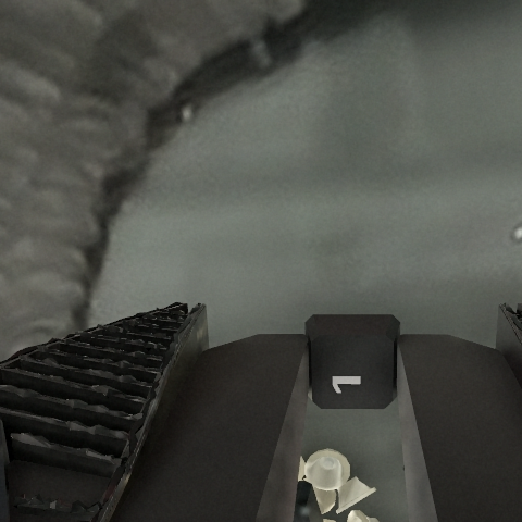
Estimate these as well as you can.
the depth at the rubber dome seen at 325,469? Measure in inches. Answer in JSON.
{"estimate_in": 6.2}
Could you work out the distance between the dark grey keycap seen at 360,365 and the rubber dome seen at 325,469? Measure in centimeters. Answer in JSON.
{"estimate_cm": 6.0}
